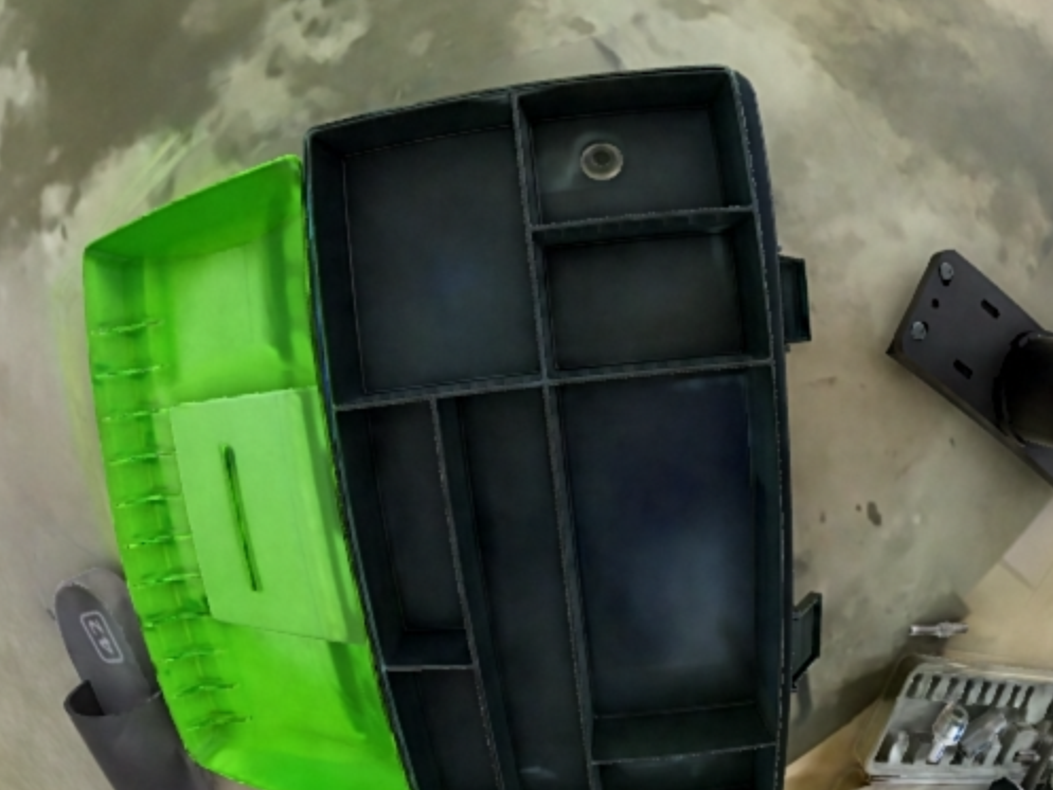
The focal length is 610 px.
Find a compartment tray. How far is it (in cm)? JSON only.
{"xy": [562, 619], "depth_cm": 28.8}
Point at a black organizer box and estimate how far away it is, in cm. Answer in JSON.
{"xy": [299, 661], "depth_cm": 36.4}
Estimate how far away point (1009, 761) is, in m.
0.334
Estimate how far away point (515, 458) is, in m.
0.280
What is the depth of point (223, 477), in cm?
32.9
